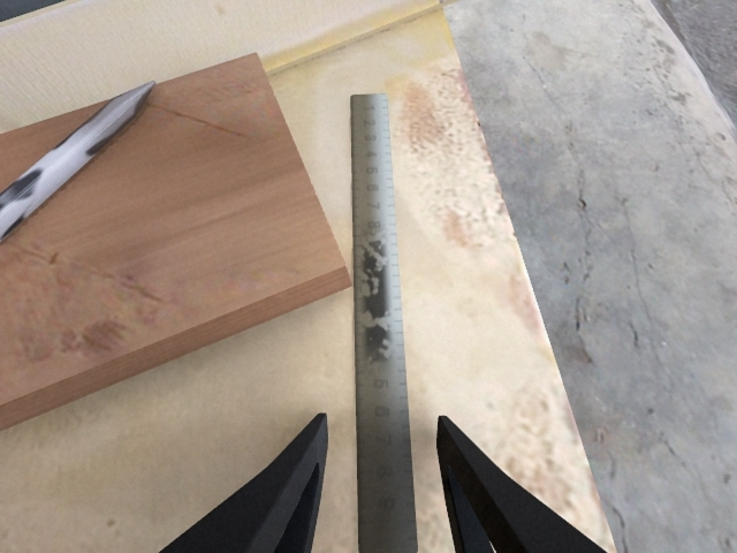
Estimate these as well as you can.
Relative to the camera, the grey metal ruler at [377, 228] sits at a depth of 4.8 inches.
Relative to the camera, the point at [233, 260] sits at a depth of 3.5 inches.
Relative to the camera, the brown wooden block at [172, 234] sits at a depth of 3.6 inches.
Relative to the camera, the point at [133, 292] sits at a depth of 3.4 inches.
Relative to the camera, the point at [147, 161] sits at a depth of 3.9 inches.
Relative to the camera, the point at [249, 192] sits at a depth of 3.8 inches.
